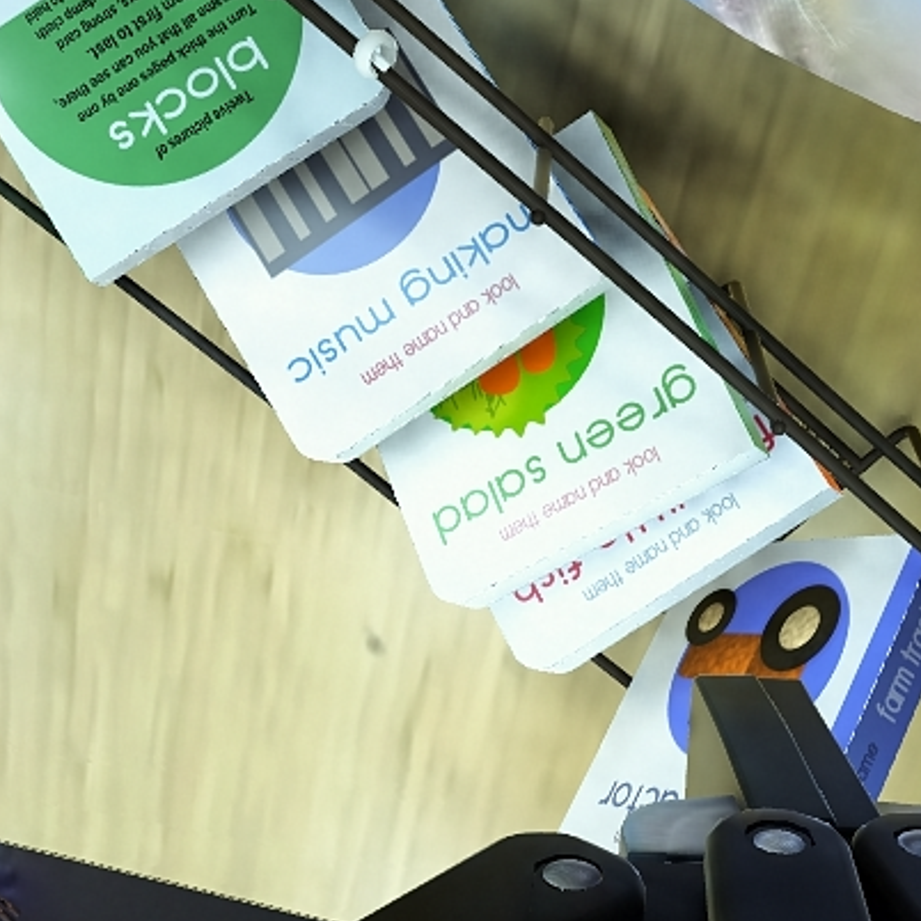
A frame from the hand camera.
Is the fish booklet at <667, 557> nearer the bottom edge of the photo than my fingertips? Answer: No
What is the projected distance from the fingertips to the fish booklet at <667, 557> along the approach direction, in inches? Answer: Roughly 7.3 in
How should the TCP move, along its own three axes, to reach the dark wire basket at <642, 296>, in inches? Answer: 0.2 in right, 1.3 in up, 5.5 in forward
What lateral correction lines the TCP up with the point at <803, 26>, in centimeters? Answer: 3.8 cm right
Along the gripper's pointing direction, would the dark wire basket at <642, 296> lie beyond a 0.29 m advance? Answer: No
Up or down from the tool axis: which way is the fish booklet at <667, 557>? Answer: Down
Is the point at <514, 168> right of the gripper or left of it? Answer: Left
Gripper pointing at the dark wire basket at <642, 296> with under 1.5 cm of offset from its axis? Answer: No
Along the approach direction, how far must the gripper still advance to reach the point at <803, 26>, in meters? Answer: Roughly 0.164 m
